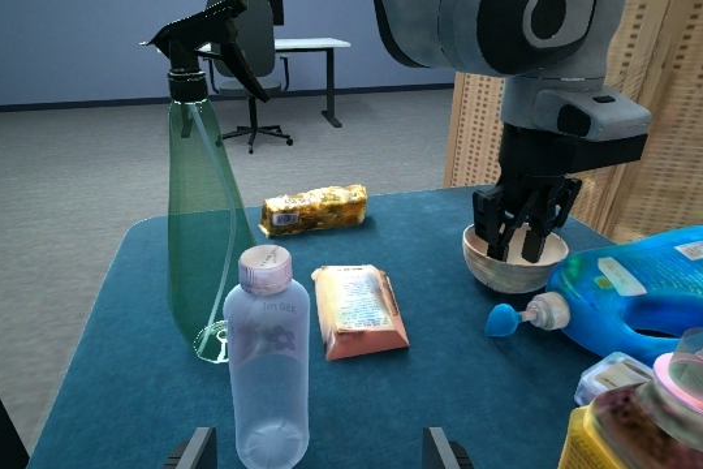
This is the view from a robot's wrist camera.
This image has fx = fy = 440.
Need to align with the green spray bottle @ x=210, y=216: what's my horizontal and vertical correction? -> 3.7 inches left, then 3.1 inches up
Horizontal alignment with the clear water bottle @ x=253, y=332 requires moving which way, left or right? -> Left
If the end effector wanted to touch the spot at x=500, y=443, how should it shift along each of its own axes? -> 5.5 inches right, then 3.8 inches down, then 5.8 inches forward
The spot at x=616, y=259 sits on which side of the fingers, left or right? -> Right
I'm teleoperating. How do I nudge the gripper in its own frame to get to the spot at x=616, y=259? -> 11.8 inches right, then 1.1 inches up, then 10.5 inches forward
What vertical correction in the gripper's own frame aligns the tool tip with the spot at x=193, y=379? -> 3.0 inches down
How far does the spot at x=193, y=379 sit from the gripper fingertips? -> 10.2 inches
